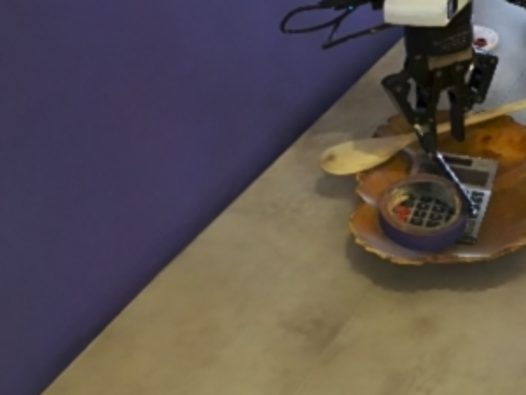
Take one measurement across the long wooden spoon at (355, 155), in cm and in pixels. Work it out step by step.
Actual size ≈ 10.2 cm
Edge pixels: (318, 162), (403, 148)
Apparent size = √((403 − 318)² + (162 − 148)²) = 86 px
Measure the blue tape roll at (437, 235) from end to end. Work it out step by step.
Actual size ≈ 9.4 cm
Edge pixels: (379, 212), (468, 212)
Apparent size = 468 − 379 = 89 px
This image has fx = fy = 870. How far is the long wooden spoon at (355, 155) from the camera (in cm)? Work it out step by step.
Depth = focal length × actual size ÷ apparent size = 870 × 10.2 ÷ 86 = 103.2 cm
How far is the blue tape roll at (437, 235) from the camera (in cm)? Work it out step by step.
Depth = focal length × actual size ÷ apparent size = 870 × 9.4 ÷ 89 = 91.9 cm
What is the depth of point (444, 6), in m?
0.840
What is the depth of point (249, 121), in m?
1.070
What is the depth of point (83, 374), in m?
0.816
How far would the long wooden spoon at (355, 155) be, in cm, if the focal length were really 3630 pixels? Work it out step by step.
Depth = focal length × actual size ÷ apparent size = 3630 × 10.2 ÷ 86 = 430.5 cm
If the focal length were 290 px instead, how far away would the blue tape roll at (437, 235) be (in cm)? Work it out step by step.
Depth = focal length × actual size ÷ apparent size = 290 × 9.4 ÷ 89 = 30.6 cm
